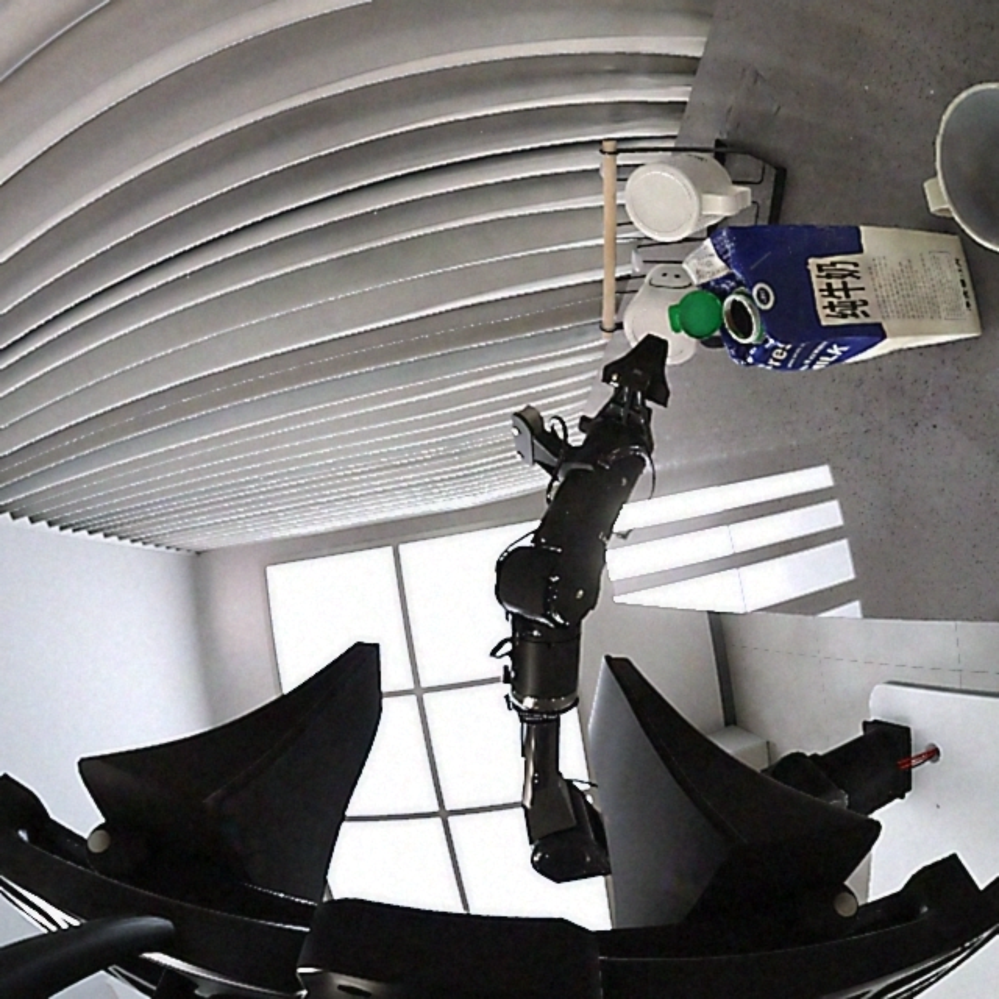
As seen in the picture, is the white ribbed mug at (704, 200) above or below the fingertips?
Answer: The white ribbed mug at (704, 200) appears above the fingertips in the picture.
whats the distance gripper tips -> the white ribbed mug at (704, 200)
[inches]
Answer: Approximately 16.9 inches.
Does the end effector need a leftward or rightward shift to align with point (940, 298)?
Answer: Right, judging by the image.
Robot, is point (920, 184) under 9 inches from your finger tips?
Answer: no
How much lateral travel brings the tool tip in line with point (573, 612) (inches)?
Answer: Best guess: 1.9 inches right.
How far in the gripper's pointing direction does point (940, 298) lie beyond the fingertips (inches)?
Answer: 5.7 inches along the approach axis.
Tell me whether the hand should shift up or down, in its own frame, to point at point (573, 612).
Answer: Move down.
